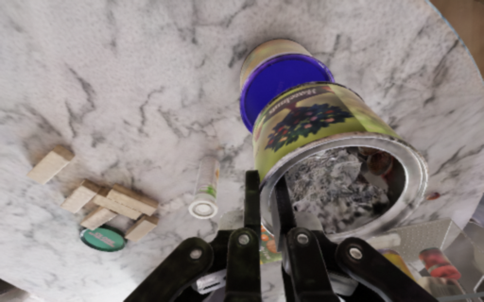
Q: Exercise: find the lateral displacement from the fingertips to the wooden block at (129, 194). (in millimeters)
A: 191 mm left.
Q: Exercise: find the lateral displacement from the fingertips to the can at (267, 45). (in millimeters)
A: 13 mm right.
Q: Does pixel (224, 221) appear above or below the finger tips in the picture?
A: Below.
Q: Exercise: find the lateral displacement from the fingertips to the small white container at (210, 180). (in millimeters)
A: 53 mm left.
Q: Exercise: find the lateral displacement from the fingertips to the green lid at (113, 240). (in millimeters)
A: 265 mm left.
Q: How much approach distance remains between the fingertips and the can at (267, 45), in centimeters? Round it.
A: 14 cm.
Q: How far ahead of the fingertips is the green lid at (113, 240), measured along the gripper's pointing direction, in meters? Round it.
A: 0.15 m.
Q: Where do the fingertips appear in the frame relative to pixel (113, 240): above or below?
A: Above.
